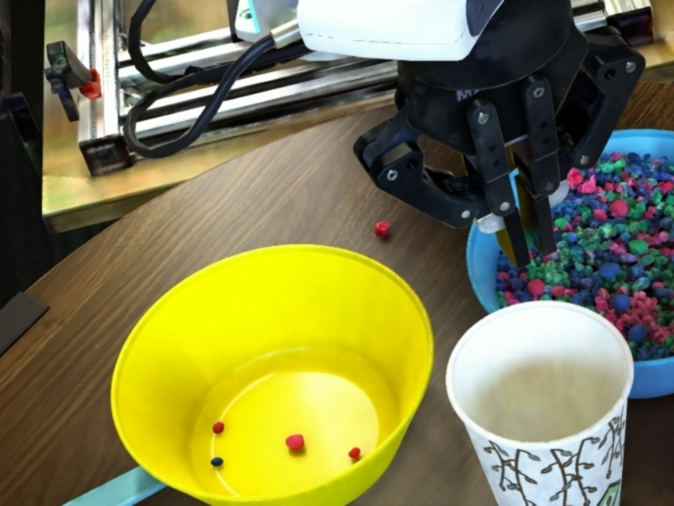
Q: Who's closer to the camera, the yellow bowl seen at (280, 354) or the spot at (542, 172)?
A: The spot at (542, 172)
Q: Who's closer to the camera, the spot at (149, 360) or the spot at (549, 466)?
A: The spot at (549, 466)
Q: Who's closer to the camera, the paper cup seen at (571, 414) or the spot at (352, 43)?
A: The spot at (352, 43)
